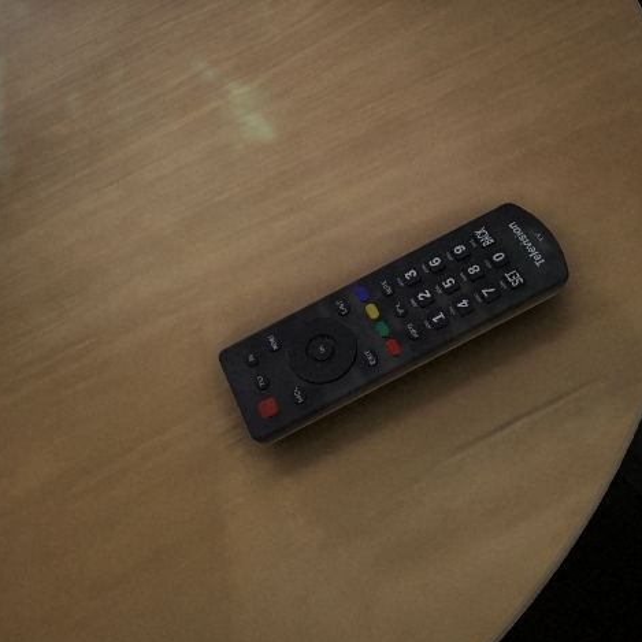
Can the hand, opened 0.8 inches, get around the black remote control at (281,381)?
no

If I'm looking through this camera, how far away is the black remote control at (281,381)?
10.8 inches

